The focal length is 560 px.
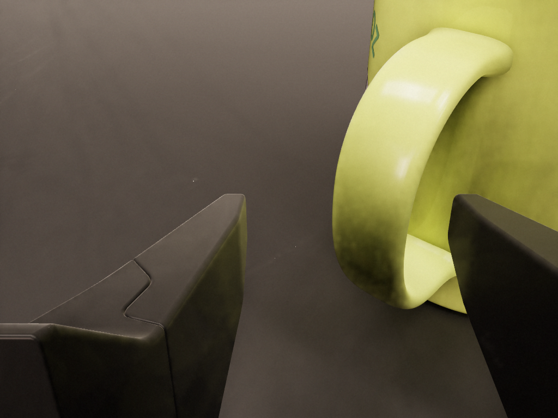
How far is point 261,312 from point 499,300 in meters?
0.085

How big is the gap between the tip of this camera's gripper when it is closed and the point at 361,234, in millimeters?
5

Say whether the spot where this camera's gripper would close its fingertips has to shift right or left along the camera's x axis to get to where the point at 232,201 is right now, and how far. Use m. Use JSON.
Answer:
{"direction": "left", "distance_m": 0.022}

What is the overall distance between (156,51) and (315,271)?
19.5 centimetres

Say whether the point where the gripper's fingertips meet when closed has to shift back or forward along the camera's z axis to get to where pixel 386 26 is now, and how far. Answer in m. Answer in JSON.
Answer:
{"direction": "forward", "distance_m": 0.026}

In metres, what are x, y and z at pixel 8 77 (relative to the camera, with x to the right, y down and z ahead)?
(-0.140, -0.068, 0.288)

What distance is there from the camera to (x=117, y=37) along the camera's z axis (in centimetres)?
33.2

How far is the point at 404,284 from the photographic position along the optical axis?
0.122m

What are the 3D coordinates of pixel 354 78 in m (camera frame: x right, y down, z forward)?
(0.039, -0.067, 0.287)

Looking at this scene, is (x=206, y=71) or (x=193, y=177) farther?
(x=206, y=71)

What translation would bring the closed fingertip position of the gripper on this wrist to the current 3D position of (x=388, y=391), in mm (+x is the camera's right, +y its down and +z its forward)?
(14, 44, 30)

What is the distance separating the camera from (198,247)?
8.0cm

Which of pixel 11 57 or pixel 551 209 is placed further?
pixel 11 57

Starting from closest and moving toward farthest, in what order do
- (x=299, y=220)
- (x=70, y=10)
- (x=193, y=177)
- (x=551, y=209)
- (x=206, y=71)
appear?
(x=551, y=209) → (x=299, y=220) → (x=193, y=177) → (x=206, y=71) → (x=70, y=10)

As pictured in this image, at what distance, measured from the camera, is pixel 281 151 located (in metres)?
0.231

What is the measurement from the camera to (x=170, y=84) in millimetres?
281

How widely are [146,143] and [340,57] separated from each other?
0.128 meters

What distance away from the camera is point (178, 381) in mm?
66

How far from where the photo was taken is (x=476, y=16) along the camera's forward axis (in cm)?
11.3

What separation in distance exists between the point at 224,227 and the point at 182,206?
0.116 meters

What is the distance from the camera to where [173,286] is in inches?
2.69

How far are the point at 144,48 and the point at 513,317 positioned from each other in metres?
0.282

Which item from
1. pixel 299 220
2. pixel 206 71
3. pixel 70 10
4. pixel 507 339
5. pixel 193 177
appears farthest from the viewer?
pixel 70 10

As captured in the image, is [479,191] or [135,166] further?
[135,166]

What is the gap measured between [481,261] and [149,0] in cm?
35.4

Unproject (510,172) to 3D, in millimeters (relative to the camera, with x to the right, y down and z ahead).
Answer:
(53, -8, 128)

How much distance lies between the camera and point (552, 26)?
10.7 centimetres
